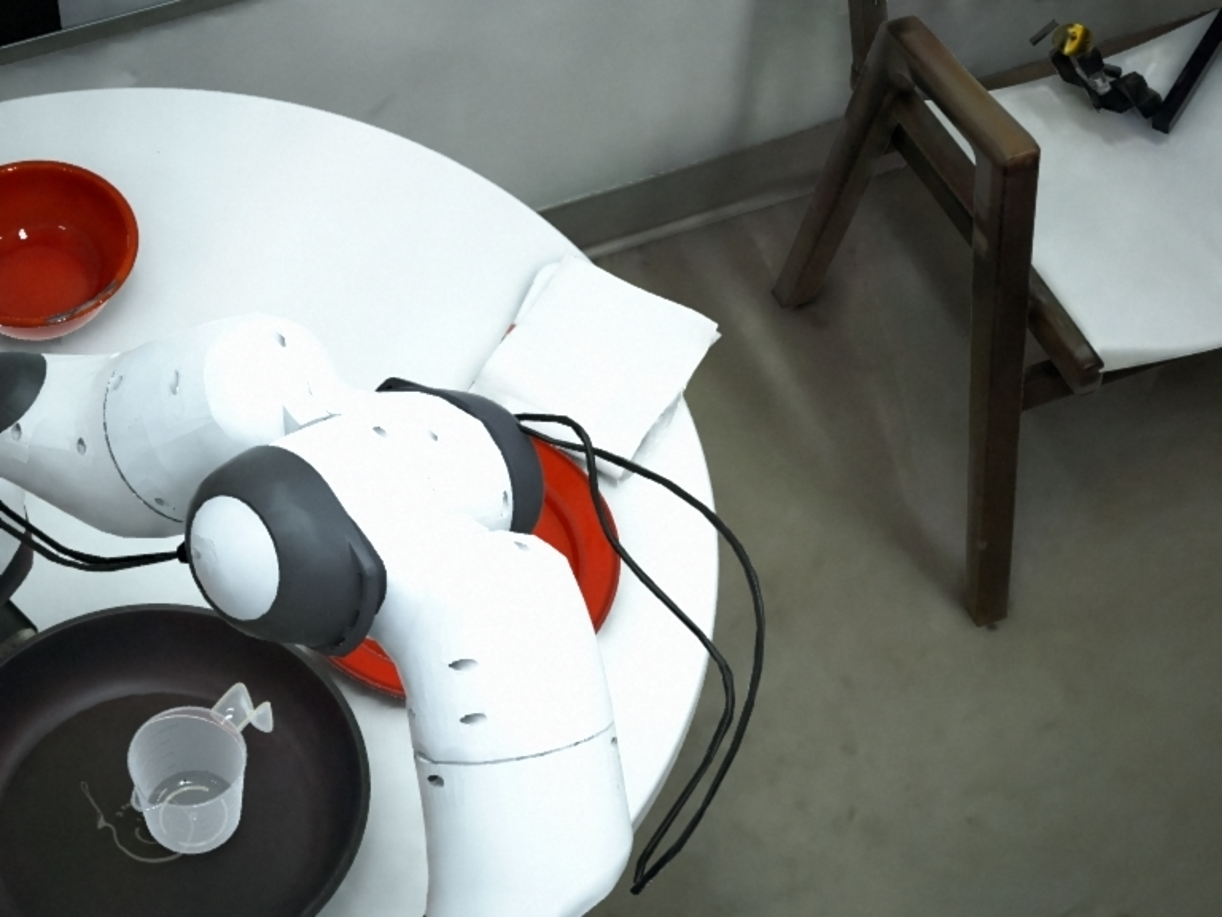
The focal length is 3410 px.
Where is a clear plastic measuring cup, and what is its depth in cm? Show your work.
Location: (212, 801)
Opposite edges: (132, 740), (243, 779)
Apparent size = sqrt((243 - 132)**2 + (779 - 740)**2) = 118 px
Real size ~ 8.7 cm
Distance = focal length * real size / apparent size = 3410 * 8.7 / 118 = 251.4 cm
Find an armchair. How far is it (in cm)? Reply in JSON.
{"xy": [1041, 190], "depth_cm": 329.8}
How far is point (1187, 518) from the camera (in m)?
3.557
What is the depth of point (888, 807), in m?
3.341
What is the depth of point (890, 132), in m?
3.326
